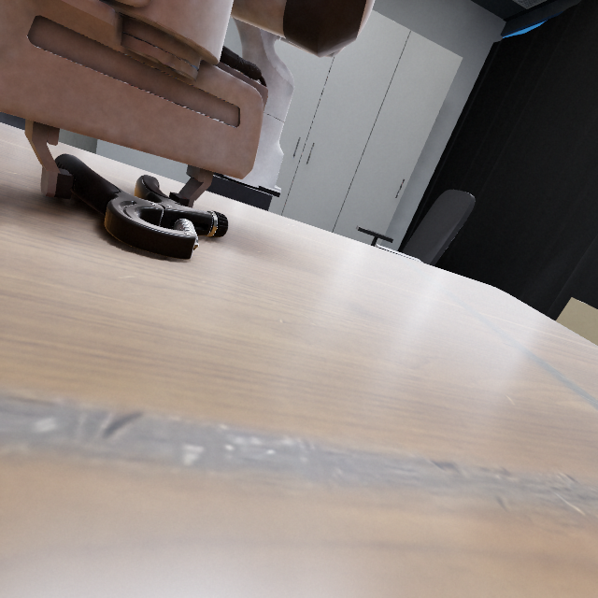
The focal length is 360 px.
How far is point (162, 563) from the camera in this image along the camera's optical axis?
74 mm

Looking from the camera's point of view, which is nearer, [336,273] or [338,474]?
[338,474]

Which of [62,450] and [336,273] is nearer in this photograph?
[62,450]

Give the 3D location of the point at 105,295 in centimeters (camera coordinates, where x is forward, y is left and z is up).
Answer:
(16.1, 8.7, 0.1)

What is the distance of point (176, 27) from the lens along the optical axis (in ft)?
0.708

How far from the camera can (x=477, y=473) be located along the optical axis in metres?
0.138

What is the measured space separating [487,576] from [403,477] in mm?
32

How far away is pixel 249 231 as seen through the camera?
376 millimetres

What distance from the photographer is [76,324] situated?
0.135 meters

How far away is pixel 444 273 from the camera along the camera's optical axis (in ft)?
1.931

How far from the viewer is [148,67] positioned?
0.789 ft

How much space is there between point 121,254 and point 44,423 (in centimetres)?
13.4

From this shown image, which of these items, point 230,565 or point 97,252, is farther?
point 97,252

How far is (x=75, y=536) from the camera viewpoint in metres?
0.073

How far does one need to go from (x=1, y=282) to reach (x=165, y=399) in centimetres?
8.9

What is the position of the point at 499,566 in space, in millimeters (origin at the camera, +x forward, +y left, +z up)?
(102, -57, -76)

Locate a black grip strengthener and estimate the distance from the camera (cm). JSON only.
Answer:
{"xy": [138, 226], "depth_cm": 21.5}

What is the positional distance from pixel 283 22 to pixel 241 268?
209mm
